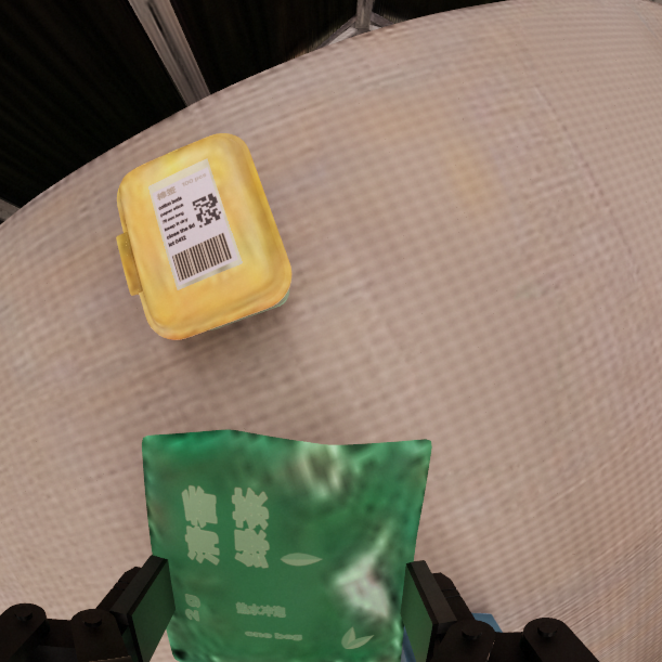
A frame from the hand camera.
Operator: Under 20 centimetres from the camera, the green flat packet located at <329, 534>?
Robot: yep
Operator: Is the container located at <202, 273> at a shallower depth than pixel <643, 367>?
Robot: yep
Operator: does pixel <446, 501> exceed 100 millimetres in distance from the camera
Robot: yep
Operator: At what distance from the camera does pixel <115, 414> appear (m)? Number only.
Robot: 0.233
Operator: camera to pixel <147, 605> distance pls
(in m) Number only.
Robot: 0.088
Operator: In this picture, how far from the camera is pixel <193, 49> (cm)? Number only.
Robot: 54.2
